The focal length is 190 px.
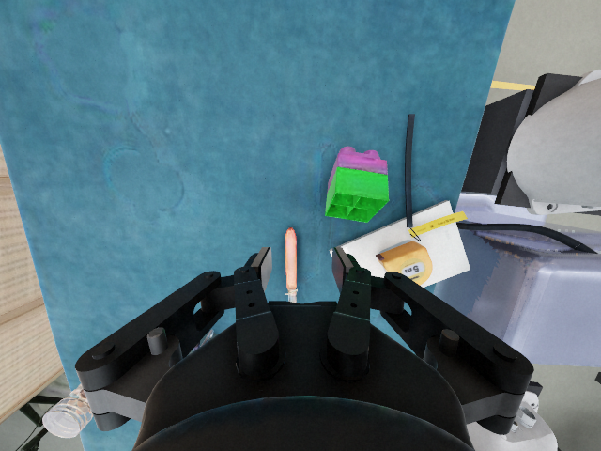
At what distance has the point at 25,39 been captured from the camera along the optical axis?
25.4 centimetres

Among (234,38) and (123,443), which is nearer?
(234,38)

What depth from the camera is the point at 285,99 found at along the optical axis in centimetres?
26.2

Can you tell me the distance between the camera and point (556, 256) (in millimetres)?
294

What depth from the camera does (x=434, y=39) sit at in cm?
24.2

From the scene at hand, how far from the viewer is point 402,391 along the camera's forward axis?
4.9cm

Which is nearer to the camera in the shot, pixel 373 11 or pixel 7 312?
pixel 373 11

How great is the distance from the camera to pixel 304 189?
29.1cm

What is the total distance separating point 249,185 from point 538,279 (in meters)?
0.473

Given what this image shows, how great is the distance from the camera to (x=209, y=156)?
0.928 feet

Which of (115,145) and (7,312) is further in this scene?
(7,312)

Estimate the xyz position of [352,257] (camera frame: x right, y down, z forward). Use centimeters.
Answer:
(3.8, 2.4, 13.9)

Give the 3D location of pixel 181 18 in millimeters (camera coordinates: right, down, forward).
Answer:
(-154, -268, 244)

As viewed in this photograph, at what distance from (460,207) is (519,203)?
0.400 metres

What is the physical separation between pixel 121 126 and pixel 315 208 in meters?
0.310

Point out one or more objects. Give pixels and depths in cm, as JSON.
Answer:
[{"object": "green toy block", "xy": [342, 203], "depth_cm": 23.8}, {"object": "purple toy block", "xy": [376, 166], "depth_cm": 22.6}, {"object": "ladle", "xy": [293, 270], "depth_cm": 29.8}]

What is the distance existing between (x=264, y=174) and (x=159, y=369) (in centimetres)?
25.9

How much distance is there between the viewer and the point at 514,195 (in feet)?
0.913
